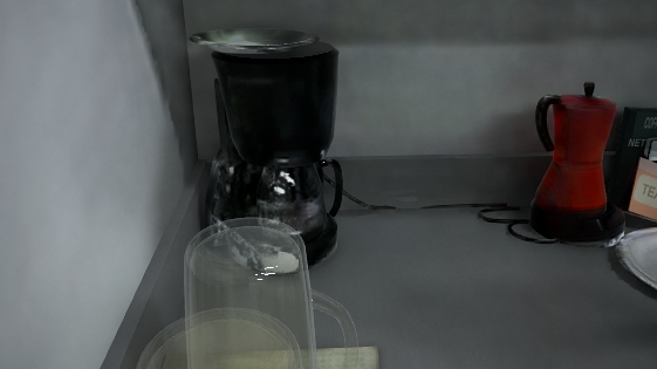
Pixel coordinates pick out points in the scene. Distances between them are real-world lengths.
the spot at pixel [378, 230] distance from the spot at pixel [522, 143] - 12.4 inches.
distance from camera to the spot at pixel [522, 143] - 41.3 inches.
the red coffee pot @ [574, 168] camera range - 36.2 inches.
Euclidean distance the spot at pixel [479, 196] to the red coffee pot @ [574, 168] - 7.6 inches.
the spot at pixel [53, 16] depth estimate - 17.7 inches.
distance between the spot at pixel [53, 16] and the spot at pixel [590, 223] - 32.2 inches.
